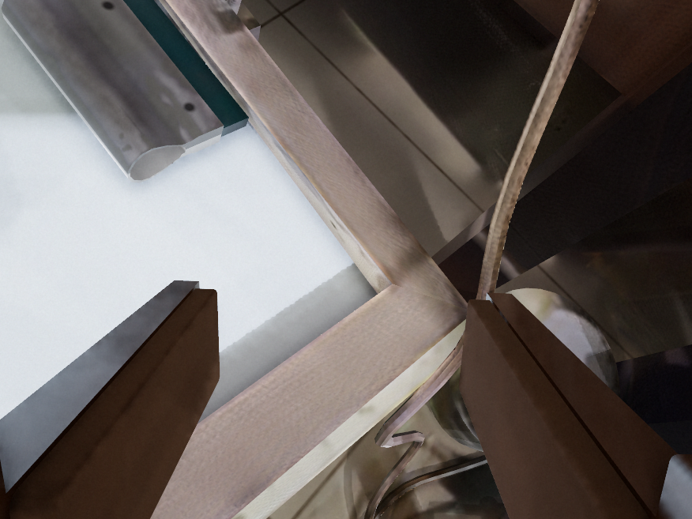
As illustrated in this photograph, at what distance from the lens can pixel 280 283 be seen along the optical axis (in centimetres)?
29.8

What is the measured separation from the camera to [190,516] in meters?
0.222

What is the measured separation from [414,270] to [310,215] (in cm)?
7.1

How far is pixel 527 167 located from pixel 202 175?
7.00 inches

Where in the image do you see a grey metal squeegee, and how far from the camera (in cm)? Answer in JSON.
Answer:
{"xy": [92, 23], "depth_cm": 30.0}

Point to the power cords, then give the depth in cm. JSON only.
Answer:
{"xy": [402, 490], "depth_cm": 51.1}

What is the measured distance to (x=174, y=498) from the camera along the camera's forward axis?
223 millimetres

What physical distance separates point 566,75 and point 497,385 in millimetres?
176

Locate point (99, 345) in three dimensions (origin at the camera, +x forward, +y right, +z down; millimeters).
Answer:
(58, -27, 9)

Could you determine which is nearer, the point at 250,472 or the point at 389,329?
the point at 250,472

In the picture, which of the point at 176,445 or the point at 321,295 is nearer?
the point at 176,445

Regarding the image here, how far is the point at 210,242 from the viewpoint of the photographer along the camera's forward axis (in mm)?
295

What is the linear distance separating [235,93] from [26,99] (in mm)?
111

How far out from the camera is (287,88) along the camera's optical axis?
310 millimetres

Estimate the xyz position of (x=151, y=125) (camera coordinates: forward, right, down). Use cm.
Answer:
(28.0, -10.0, -6.9)

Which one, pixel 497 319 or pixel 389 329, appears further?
pixel 389 329

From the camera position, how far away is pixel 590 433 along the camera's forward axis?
4.5 cm

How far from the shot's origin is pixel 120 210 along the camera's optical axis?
0.288m

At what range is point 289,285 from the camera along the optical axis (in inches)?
11.75
